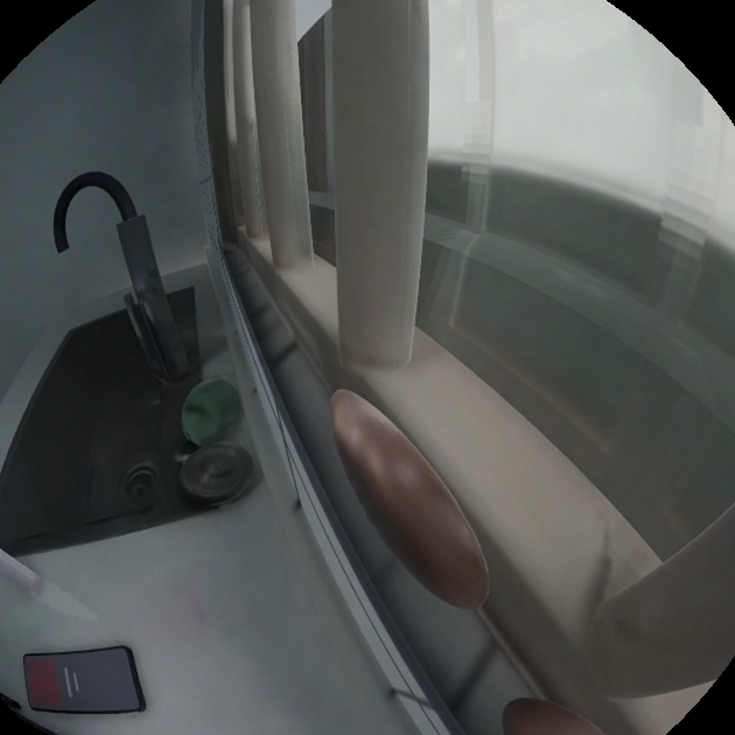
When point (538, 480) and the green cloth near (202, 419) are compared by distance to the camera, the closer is point (538, 480).
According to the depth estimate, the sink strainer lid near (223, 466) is 31.5 cm from the camera.
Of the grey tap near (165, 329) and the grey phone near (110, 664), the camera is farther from the grey tap.
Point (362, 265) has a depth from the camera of 7.5 cm.
